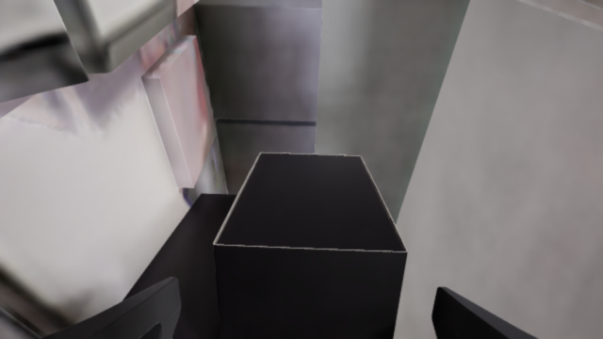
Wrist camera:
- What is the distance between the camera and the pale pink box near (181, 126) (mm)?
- 181 mm
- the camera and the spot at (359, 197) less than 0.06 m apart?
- No
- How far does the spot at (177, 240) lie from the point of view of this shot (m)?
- 0.190 m
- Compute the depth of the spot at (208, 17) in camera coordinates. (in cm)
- 22.4 cm
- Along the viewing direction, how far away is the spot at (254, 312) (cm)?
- 10.5 cm
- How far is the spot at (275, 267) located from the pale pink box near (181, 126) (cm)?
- 11.6 cm
